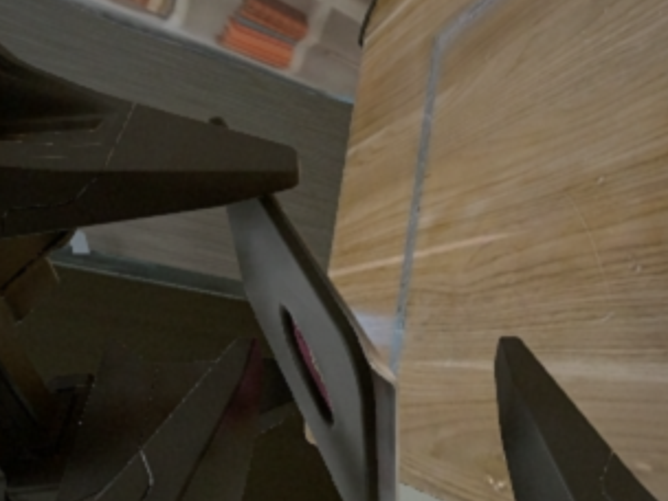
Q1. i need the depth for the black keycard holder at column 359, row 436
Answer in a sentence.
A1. The estimated depth of the black keycard holder at column 359, row 436 from the camera is 97 mm.

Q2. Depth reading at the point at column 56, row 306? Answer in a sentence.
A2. In this image, the depth of the point at column 56, row 306 is roughly 1772 mm.

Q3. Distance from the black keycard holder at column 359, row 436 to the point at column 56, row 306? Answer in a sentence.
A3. The Euclidean distance from the point at column 56, row 306 to the black keycard holder at column 359, row 436 measures 1863 mm.

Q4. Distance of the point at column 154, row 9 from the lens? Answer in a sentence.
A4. The image puts the point at column 154, row 9 at a depth of 1026 mm.

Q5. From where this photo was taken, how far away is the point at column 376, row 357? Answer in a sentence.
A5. Seen from the camera, the point at column 376, row 357 lies at a depth of 92 mm.

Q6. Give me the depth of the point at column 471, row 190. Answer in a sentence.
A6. The estimated depth of the point at column 471, row 190 from the camera is 525 mm.

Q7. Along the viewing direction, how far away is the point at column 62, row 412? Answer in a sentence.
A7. The z-distance from the camera to the point at column 62, row 412 is 174 mm.

